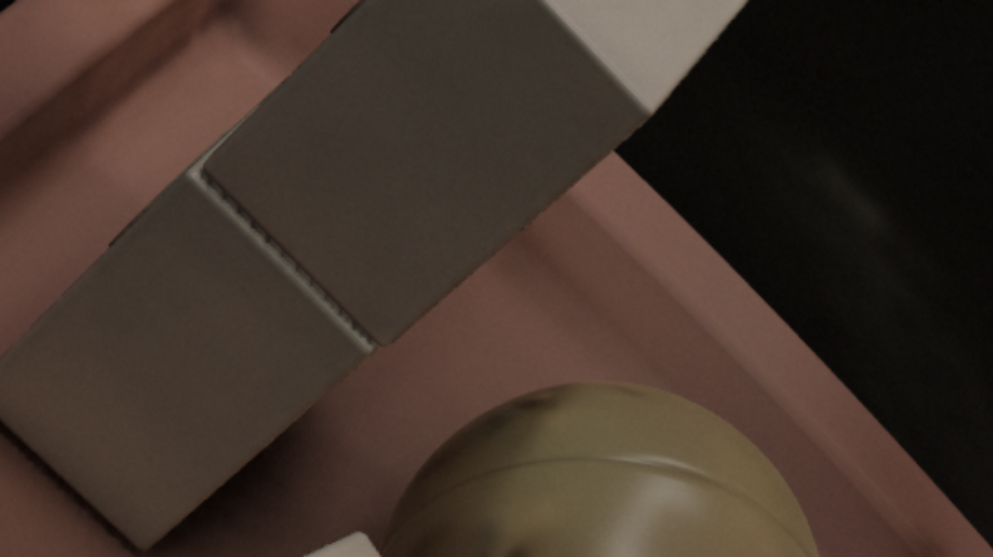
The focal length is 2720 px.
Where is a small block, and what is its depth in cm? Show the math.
Location: (184, 405)
Endpoints: (127, 226), (308, 408)
Apparent size = √((308 − 127)² + (408 − 226)²) = 257 px
Actual size ≈ 2.1 cm
Depth = focal length × actual size ÷ apparent size = 2720 × 2.1 ÷ 257 = 22.2 cm
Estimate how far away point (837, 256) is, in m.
0.36
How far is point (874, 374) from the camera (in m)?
0.35
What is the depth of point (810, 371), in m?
0.32
